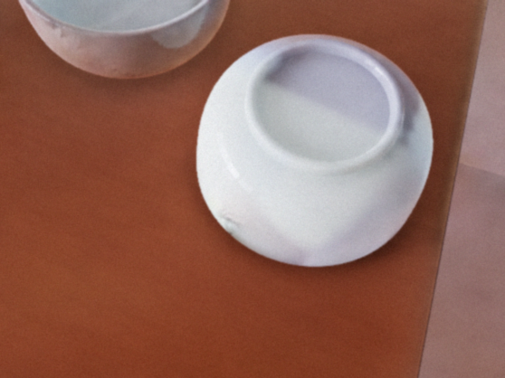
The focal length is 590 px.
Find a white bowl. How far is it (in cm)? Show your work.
Location: (299, 173)
Endpoints: (276, 260), (350, 39)
Apparent size = sqrt((350 - 276)^2 + (260 - 39)^2) = 233 px
Physical size ≈ 10.6 cm
Depth = focal length * physical size / apparent size = 590 * 10.6 / 233 = 26.8 cm
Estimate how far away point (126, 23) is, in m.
0.335
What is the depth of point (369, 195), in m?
0.250
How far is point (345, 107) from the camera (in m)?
0.261
